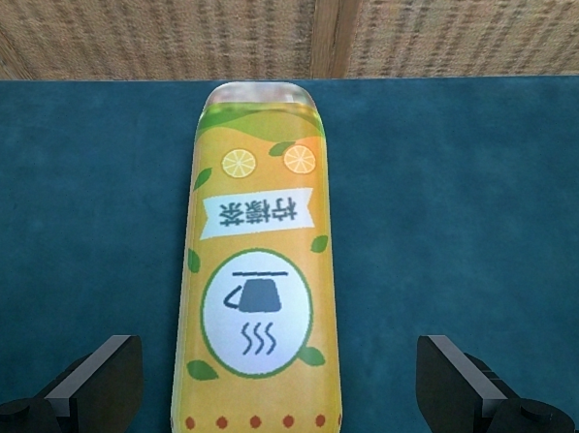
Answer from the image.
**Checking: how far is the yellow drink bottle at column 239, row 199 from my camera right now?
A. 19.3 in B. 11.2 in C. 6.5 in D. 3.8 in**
C

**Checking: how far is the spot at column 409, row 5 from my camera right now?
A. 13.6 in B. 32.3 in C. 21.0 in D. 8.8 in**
C

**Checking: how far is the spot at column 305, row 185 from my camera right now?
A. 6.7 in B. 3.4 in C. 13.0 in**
A

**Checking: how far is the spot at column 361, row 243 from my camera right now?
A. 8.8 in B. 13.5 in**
A

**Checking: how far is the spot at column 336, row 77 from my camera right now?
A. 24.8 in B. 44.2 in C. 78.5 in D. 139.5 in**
A

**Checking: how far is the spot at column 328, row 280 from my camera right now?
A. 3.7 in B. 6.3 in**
B

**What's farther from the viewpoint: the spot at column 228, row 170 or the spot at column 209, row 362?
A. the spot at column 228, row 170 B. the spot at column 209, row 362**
A

